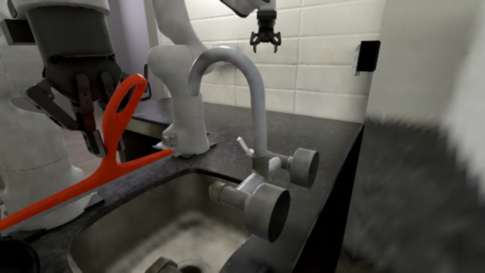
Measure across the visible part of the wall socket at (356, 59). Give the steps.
Real size: about 8.1 cm
Opposite edges: (356, 47), (356, 75)
Apparent size = 75 - 47 = 28 px
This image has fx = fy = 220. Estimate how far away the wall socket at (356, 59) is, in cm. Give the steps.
Depth = focal length * real size / apparent size = 220 * 8.1 / 28 = 63.6 cm
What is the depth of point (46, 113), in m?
0.250
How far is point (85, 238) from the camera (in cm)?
54.2
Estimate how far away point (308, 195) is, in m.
0.607
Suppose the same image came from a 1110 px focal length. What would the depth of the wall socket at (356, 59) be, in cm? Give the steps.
Depth = focal length * real size / apparent size = 1110 * 8.1 / 28 = 321.1 cm
